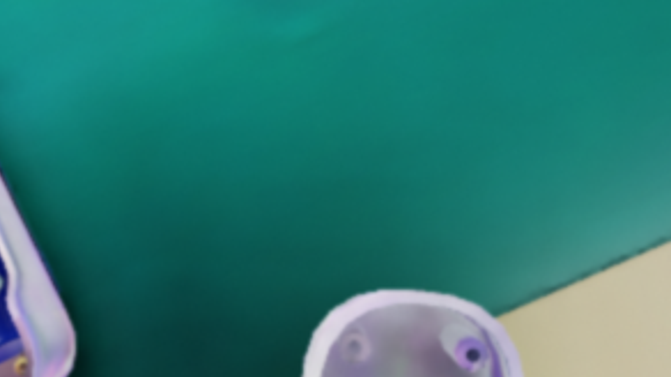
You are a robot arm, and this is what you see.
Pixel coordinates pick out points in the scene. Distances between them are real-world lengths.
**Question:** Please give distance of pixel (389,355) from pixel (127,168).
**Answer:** Roughly 11.7 centimetres.

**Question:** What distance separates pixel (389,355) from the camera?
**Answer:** It's about 16.9 centimetres away.

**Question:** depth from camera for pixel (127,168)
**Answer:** It's roughly 26.7 centimetres from the lens.

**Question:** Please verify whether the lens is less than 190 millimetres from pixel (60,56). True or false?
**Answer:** False.

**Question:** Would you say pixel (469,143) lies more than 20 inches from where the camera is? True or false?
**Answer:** False.

